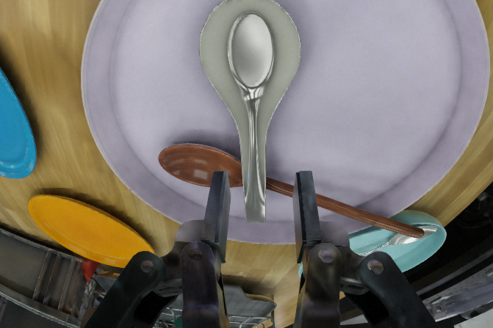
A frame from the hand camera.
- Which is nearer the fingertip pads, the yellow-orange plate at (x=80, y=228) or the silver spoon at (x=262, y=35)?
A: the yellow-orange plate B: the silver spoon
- B
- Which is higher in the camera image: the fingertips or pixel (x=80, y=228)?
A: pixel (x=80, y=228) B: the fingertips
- B
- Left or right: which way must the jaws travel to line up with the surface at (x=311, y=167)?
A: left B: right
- B
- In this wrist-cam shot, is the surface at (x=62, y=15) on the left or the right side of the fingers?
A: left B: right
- A
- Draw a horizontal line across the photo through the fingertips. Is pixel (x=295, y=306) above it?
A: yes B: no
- B
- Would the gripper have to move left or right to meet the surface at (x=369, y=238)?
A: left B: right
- B
